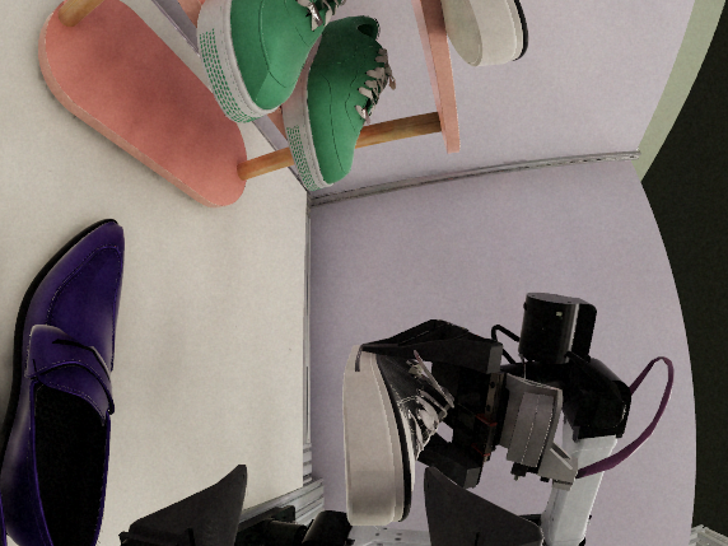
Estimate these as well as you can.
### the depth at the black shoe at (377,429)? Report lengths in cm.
17.8 cm

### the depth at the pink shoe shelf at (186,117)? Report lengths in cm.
41.7 cm

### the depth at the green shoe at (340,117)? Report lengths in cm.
32.9 cm

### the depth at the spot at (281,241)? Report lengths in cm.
72.7 cm

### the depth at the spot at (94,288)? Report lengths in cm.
23.3 cm

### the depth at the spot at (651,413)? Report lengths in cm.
59.7 cm

